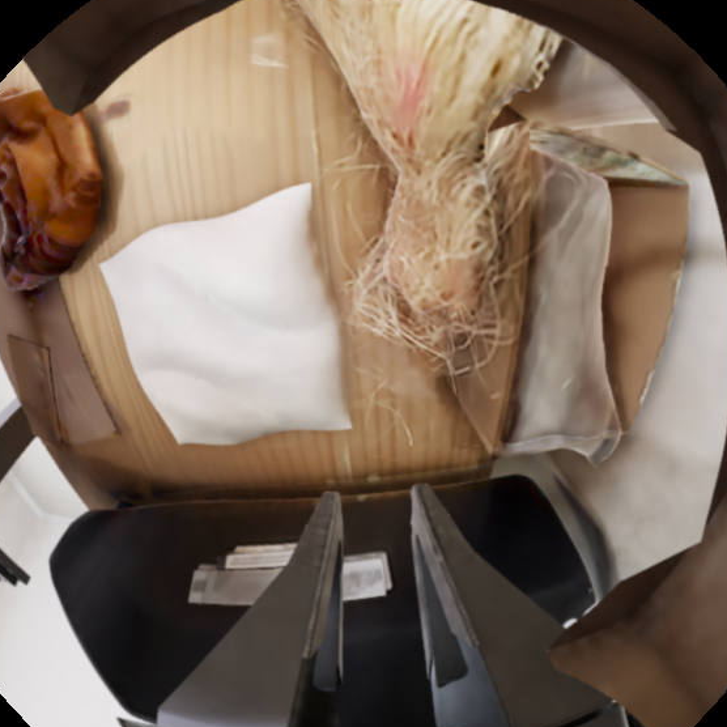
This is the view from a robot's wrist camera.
distance from fingertips to the brown rag - 21 centimeters
fingertip advance needed to reach the white cloth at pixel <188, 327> - 9 centimeters
the white cloth left/right of gripper - Left
the spot at pixel <89, 204> axial distance ahead of gripper - 8 centimeters
end effector to the spot at pixel <544, 94> axial - 7 centimeters
